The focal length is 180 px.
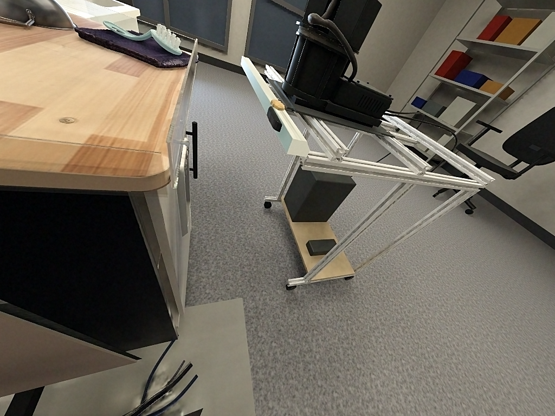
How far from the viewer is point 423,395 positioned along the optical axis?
23.74 inches

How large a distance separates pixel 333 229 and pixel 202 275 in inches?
28.62

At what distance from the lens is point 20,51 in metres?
0.161

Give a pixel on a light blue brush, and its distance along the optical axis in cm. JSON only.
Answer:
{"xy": [169, 45], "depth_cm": 26.1}

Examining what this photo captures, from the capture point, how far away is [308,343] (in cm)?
60.3

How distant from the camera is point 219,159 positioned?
1.153 metres

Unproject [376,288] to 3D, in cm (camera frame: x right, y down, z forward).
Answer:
(47.6, 38.8, 84.4)

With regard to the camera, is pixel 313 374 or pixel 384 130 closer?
pixel 384 130

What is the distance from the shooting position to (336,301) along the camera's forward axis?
0.735 m

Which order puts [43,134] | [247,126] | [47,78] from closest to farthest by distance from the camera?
[43,134], [47,78], [247,126]

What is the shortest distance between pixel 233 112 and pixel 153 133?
73.24 inches

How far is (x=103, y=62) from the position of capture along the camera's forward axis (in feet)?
0.654

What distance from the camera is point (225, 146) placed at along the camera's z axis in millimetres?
1284

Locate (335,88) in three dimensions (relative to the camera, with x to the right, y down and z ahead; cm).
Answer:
(9.8, -20.3, 29.9)

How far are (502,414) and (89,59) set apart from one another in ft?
4.722

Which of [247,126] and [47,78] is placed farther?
[247,126]

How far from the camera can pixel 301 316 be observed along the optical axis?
0.655 metres

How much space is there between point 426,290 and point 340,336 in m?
0.633
